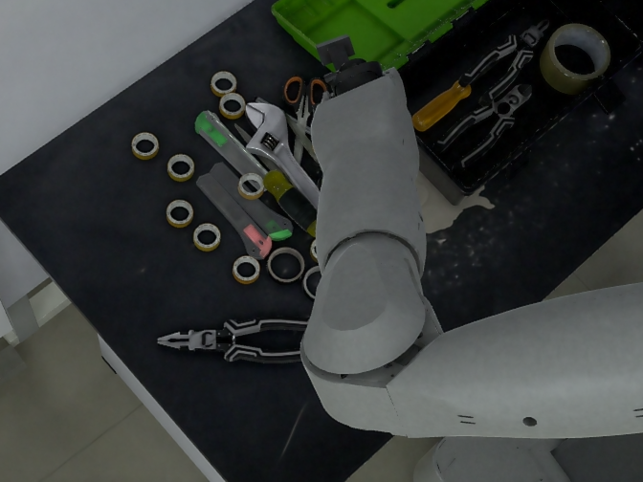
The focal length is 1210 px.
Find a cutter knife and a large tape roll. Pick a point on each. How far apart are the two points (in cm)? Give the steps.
Cutter knife: at (269, 218), depth ≈ 163.1 cm
Large tape roll: at (595, 44), depth ≈ 178.7 cm
Difference across the image ≈ 53.5 cm
Depth difference = 178.7 - 163.1 = 15.6 cm
Straight-line distance = √(difference across the image² + depth difference²) = √(53.5² + 15.6²) = 55.7 cm
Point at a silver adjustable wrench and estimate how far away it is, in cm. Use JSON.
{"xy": [299, 180], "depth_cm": 164.9}
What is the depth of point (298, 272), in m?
1.620
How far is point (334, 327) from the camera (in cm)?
98.2
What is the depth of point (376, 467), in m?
2.274
